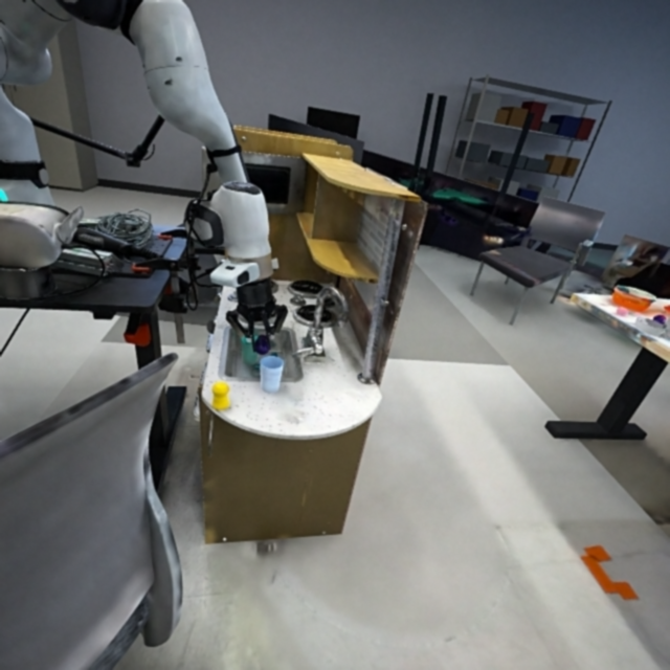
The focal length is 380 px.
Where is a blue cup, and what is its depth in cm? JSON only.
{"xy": [271, 362], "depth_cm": 81.0}
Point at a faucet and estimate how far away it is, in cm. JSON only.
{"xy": [319, 308], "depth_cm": 89.8}
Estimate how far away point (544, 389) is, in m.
2.052
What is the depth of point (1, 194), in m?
0.801
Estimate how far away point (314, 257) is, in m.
0.858
